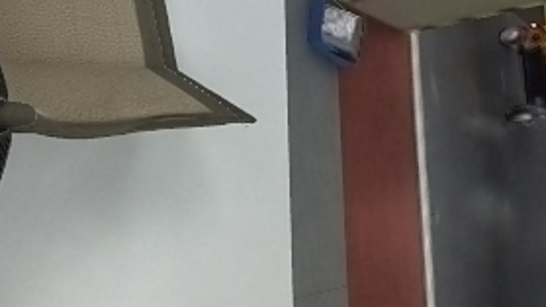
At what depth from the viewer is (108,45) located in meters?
0.33

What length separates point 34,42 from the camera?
28.5 cm

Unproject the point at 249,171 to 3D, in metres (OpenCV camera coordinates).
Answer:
(-0.023, 0.015, 0.463)

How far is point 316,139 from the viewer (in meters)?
2.08

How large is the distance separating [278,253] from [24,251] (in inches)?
9.99

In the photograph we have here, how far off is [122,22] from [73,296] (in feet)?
0.61

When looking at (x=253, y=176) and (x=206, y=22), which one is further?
(x=253, y=176)

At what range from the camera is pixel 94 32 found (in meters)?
0.32

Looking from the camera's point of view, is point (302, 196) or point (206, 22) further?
point (302, 196)

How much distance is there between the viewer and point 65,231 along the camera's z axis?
313 millimetres

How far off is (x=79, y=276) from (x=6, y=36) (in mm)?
157

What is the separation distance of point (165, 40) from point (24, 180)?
149 millimetres

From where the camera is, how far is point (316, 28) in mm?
2058

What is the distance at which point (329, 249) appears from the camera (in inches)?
83.15

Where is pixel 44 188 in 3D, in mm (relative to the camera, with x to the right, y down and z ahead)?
(-142, 22, 302)

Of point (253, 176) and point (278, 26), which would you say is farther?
point (278, 26)

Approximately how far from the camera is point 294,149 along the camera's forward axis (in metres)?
1.96

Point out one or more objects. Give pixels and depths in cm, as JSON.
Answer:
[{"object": "blue bin", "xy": [318, 34], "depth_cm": 204.3}]
